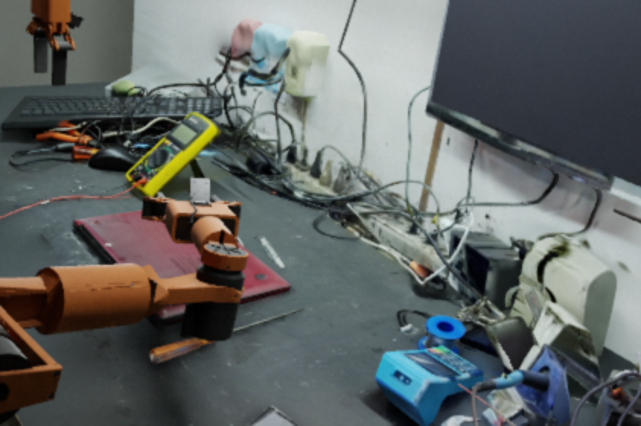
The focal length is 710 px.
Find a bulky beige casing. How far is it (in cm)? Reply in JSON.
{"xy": [562, 274], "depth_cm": 102.1}
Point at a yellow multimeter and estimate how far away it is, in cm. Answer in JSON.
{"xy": [183, 145], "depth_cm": 141.0}
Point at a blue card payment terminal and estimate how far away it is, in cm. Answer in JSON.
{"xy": [408, 384], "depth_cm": 87.4}
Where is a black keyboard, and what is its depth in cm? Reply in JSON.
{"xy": [44, 114], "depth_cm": 158.5}
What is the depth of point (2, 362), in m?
0.477
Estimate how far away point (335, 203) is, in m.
1.460
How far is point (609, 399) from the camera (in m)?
0.895
